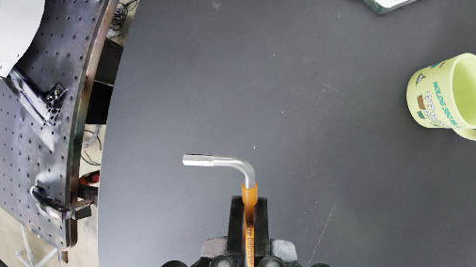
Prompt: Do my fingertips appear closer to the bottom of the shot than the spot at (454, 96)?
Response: Yep.

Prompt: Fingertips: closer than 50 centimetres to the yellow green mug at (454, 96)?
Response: Yep.

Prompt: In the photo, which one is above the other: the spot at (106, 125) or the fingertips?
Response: The spot at (106, 125).

